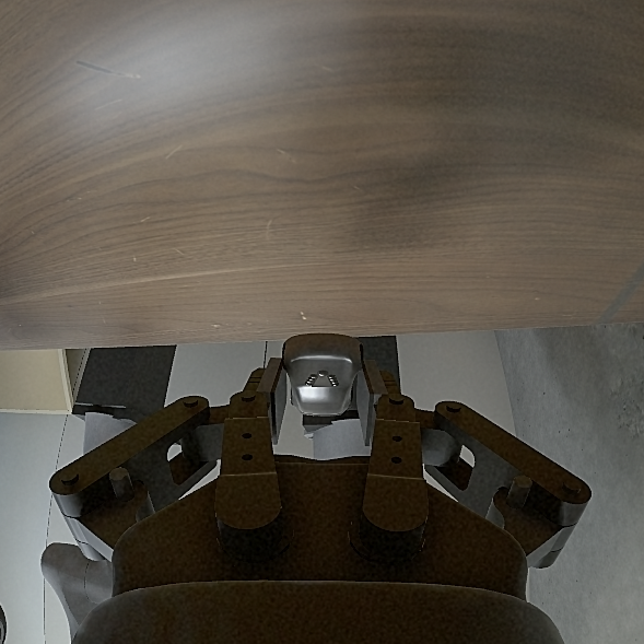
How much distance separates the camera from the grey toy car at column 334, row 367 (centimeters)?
Roughly 14.1 cm.
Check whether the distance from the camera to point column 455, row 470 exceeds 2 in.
yes
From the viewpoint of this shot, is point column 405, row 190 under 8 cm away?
no
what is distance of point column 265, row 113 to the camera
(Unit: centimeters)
Around 15.3 cm.
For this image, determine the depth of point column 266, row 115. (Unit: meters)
Estimated at 0.154 m.
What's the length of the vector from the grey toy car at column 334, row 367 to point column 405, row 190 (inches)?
Just about 4.6 in.
